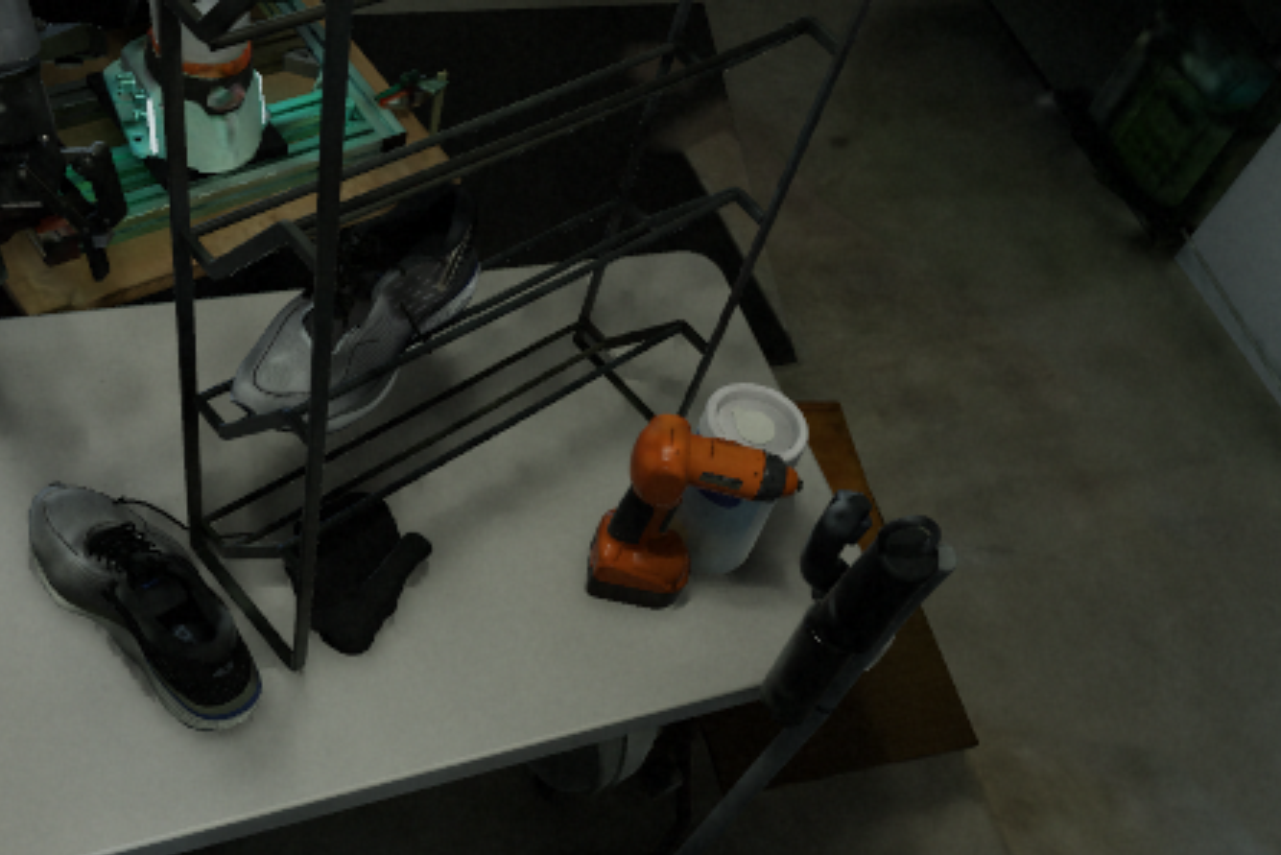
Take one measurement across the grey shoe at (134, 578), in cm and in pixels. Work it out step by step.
Actual size ≈ 29.1 cm
Opposite edges: (41, 489), (261, 699)
Size in the image = sqrt((261 - 41)^2 + (699 - 489)^2) = 304 px
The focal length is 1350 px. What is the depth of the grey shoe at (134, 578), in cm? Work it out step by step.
Depth = focal length * actual size / size in the image = 1350 * 29.1 / 304 = 129.2 cm
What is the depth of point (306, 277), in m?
2.659
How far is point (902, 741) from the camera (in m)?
2.101
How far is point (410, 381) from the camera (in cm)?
153.0
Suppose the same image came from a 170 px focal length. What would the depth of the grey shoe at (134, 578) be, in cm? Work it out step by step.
Depth = focal length * actual size / size in the image = 170 * 29.1 / 304 = 16.3 cm
